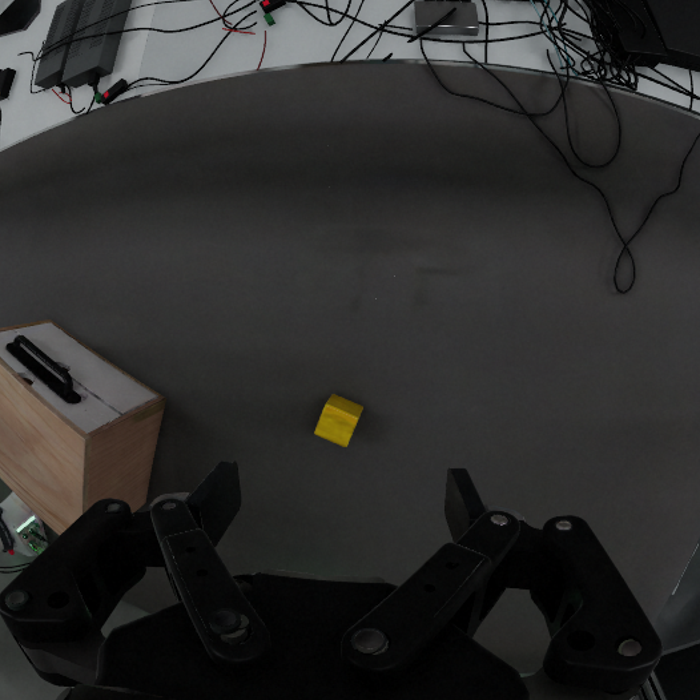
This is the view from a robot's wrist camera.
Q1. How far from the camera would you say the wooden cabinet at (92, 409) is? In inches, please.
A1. 19.5 inches

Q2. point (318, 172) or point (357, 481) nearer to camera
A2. point (318, 172)

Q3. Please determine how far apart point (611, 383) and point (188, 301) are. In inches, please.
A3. 26.5 inches

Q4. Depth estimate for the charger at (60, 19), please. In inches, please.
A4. 18.9 inches

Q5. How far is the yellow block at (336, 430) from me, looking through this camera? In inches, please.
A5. 20.8 inches

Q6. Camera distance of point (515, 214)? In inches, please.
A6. 18.9 inches

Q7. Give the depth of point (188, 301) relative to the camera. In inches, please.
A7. 23.1 inches

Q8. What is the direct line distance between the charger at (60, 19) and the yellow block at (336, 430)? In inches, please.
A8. 42.8 inches

